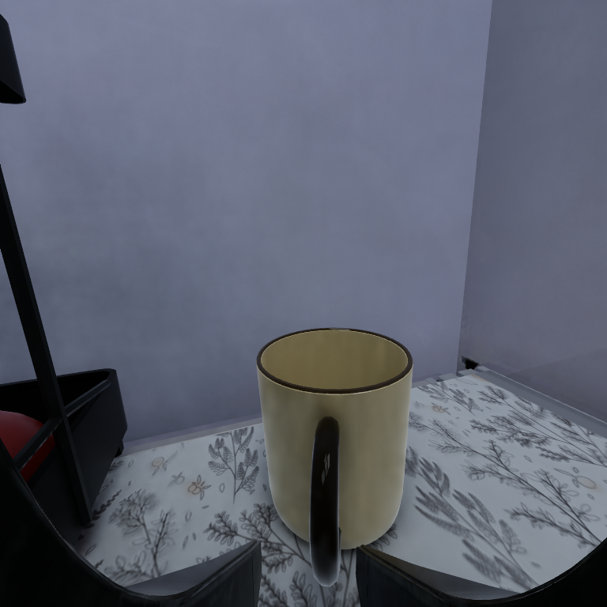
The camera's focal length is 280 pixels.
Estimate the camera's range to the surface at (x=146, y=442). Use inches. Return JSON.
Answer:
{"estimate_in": 10.6}
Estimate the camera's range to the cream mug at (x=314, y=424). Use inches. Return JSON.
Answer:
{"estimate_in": 4.6}
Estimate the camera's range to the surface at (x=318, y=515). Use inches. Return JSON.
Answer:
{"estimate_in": 3.4}
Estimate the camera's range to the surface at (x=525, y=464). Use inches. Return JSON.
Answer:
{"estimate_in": 7.2}
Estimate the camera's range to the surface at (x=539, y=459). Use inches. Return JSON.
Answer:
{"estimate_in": 7.4}
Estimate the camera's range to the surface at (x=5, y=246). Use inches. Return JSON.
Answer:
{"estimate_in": 4.1}
